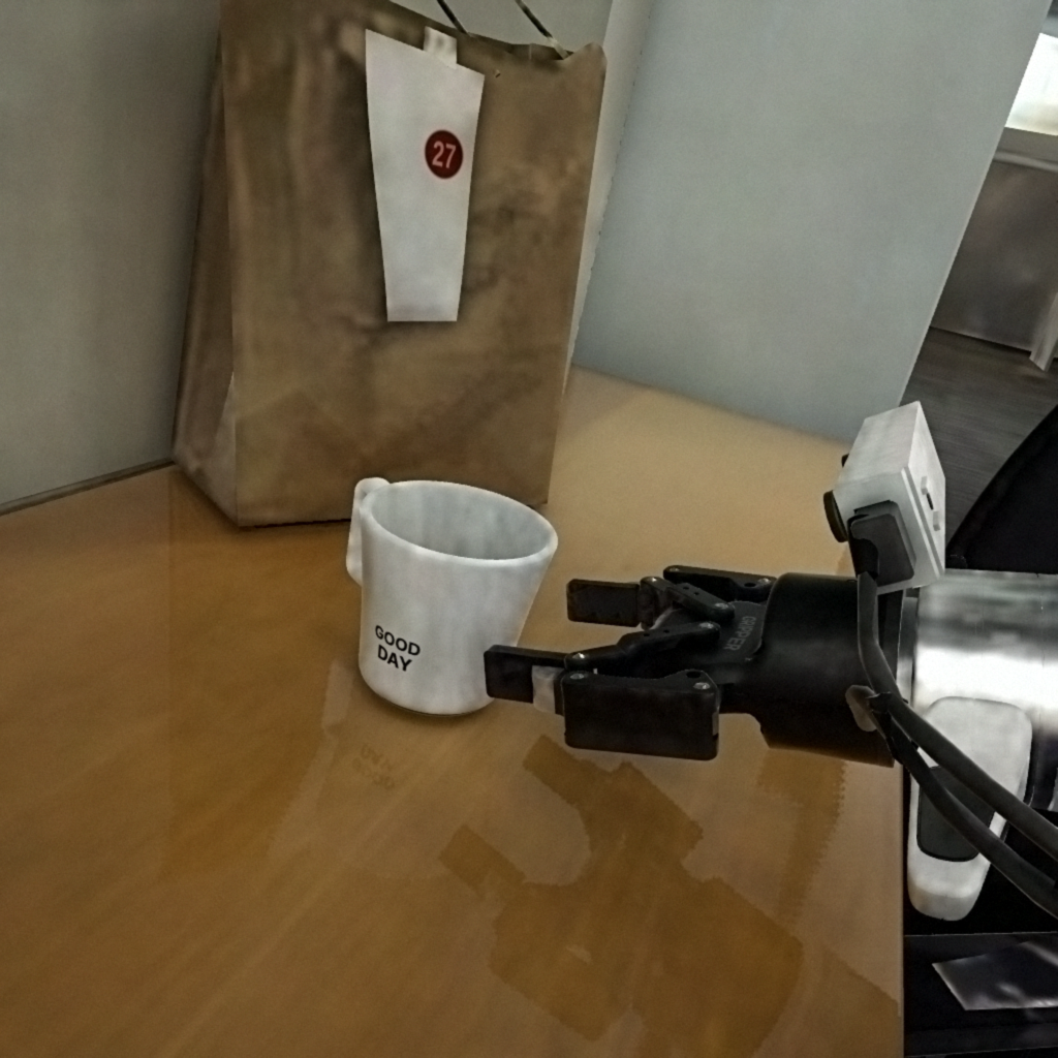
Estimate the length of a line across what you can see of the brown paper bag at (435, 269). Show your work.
Physical size ≈ 26.4 cm
Edge pixels: (194, 242), (576, 285)
Size in the image = √((576 − 194)² + (285 − 242)²) = 384 px
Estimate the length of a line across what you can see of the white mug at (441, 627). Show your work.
Physical size ≈ 12.1 cm
Edge pixels: (431, 715), (460, 484)
Size in the image = √((460 − 431)² + (715 − 484)²) = 233 px
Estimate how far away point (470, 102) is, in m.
0.541
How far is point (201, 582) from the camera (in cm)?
49.8
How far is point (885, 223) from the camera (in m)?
1.101
